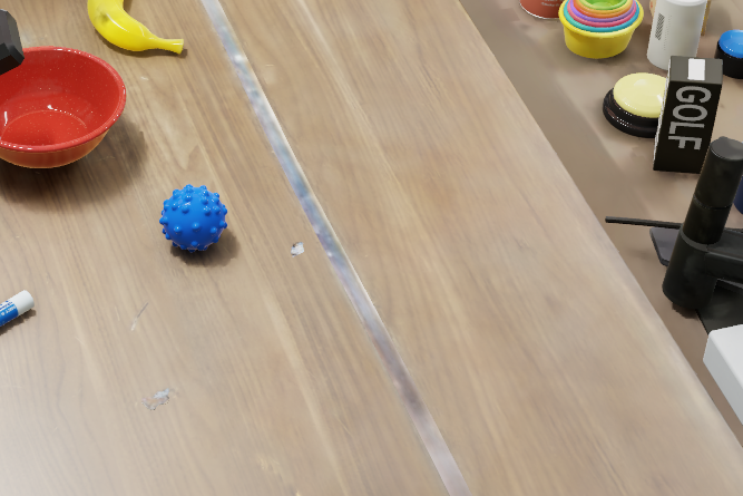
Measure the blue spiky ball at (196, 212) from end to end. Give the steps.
Actual size ≈ 6.4 cm
Edges: (176, 247), (209, 190)
Apparent size = √((209 − 176)² + (247 − 190)²) = 66 px
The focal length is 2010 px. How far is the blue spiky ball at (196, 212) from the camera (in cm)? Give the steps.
Depth = focal length × actual size / apparent size = 2010 × 6.4 / 66 = 194.9 cm
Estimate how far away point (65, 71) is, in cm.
204.1
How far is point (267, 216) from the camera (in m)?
1.95
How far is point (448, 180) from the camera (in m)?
2.01
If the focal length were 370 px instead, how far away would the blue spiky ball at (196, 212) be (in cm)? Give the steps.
Depth = focal length × actual size / apparent size = 370 × 6.4 / 66 = 35.9 cm
